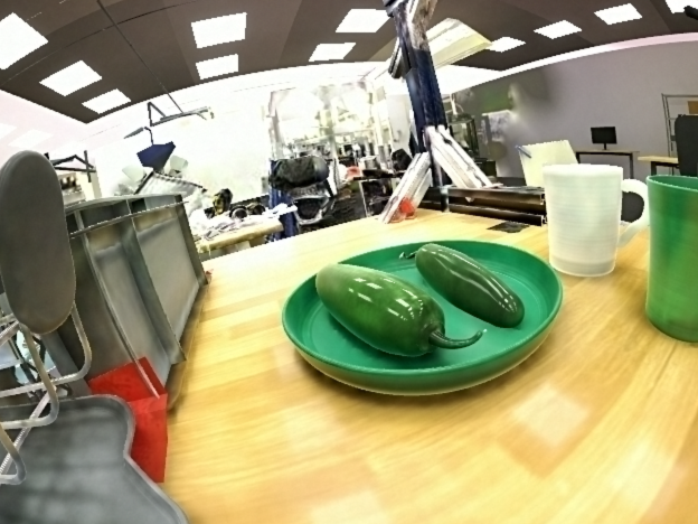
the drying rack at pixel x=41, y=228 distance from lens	6.1cm.
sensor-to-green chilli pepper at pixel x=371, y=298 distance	15.4cm.
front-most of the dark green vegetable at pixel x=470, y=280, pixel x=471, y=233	The dark green vegetable at pixel x=470, y=280.
